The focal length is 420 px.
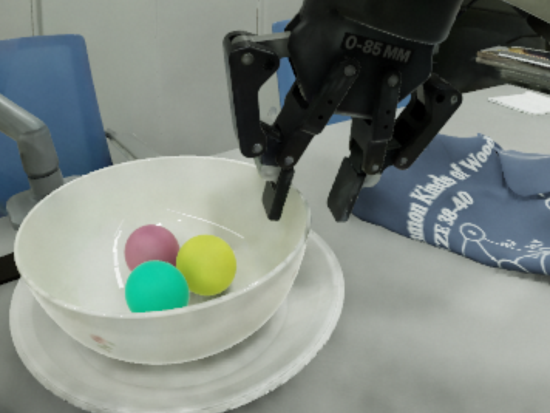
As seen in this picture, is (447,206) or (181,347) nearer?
(181,347)

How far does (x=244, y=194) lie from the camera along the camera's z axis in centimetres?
31.3

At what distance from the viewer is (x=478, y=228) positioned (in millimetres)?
343

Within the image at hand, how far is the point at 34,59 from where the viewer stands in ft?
2.365

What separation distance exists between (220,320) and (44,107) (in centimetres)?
74.7

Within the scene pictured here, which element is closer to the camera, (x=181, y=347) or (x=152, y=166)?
(x=181, y=347)

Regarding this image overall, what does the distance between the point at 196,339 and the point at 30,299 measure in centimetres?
14.6

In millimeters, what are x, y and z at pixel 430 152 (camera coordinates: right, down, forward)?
(155, -54, 403)

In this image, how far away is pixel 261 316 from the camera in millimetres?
206

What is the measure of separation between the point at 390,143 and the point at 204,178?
0.146 meters

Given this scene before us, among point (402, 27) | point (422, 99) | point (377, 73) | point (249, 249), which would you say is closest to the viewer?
point (402, 27)

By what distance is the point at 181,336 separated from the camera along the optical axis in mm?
180

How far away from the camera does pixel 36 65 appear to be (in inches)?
28.52

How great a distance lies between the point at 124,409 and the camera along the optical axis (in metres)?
0.182

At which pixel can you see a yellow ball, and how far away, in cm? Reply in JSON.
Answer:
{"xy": [217, 271], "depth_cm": 25.5}

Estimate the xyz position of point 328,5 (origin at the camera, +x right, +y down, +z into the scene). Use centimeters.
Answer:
(2.1, -8.7, 16.8)

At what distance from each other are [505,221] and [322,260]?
18.6 centimetres

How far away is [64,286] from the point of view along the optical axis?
0.817 feet
